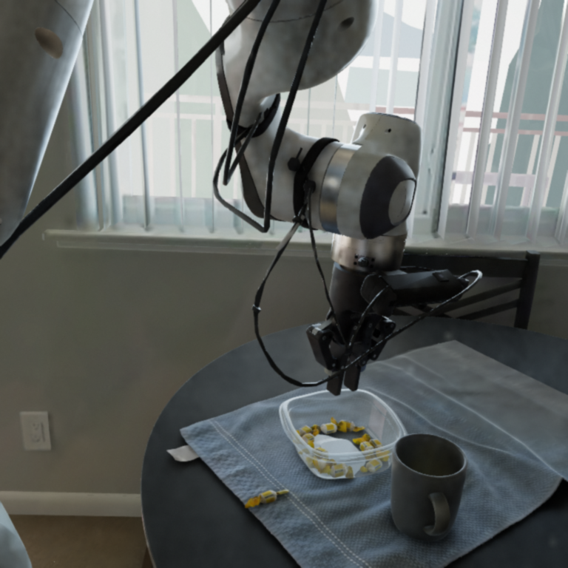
Query: What's the range from the camera to the sweet at (x=272, y=494)? (in inches)
Result: 31.4in.
Query: Depth reading at the grey mug at (x=431, y=512)? (in inches)
Result: 28.3in.
Query: How far is the grey mug at (x=431, y=512) away from the sweet at (x=272, y=494)? (in inches)
Result: 8.1in.
Query: distance camera pixel (x=178, y=518)
(in inches)
Result: 30.2in.
Query: Could you estimate how far pixel (x=538, y=395) is from the camera? (in inches)
Result: 43.2in.
Query: Depth estimate for pixel (x=272, y=265), please. (in inches)
Result: 22.7in.
Query: How far into the scene is pixel (x=74, y=29), counting from the camera? (in inches)
Result: 8.6in.
